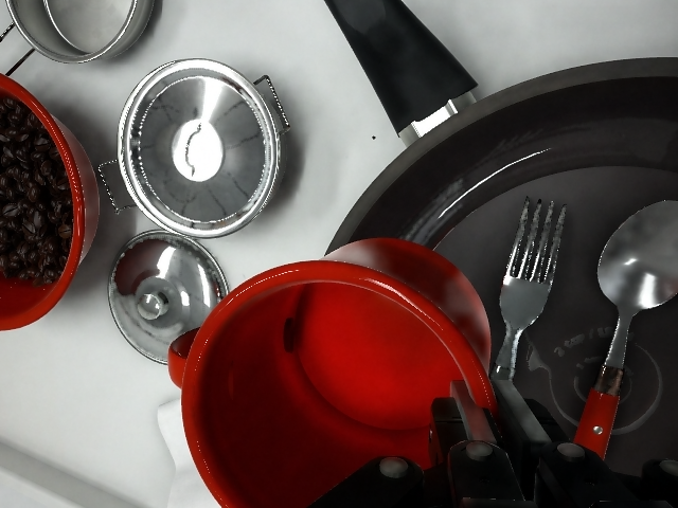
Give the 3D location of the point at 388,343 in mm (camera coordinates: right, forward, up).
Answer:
(20, 228, -36)

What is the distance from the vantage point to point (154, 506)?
1.384 ft

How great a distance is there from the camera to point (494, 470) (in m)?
0.111

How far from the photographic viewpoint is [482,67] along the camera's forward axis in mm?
304

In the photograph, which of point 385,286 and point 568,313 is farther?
point 568,313

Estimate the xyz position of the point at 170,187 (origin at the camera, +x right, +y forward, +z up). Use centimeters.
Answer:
(-9.7, 33.0, 3.8)

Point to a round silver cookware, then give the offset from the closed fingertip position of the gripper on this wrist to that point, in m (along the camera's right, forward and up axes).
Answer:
(198, 160), offset (-0.117, 0.156, 0.098)

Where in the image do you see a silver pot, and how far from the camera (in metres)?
(124, 111), 0.331 metres

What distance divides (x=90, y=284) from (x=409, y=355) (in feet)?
0.887

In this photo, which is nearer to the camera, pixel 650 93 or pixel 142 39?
pixel 650 93

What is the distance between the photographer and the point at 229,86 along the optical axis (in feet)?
1.013

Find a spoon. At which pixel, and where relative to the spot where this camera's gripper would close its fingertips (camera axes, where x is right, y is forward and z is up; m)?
(645, 278), offset (0.117, 0.129, 0.033)

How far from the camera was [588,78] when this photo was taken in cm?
24.0

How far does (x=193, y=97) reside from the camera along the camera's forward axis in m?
0.315

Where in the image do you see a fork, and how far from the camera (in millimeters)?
[528,295], 298 millimeters

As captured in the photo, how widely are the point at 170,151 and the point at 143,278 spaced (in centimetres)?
9.6

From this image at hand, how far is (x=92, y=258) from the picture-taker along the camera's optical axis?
400 mm

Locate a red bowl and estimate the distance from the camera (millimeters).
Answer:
[16, 307], 372 millimeters

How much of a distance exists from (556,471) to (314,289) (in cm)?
13.6

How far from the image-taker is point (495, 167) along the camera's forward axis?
0.301 m

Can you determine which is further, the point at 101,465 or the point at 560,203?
the point at 101,465

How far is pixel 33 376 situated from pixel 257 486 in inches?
12.95
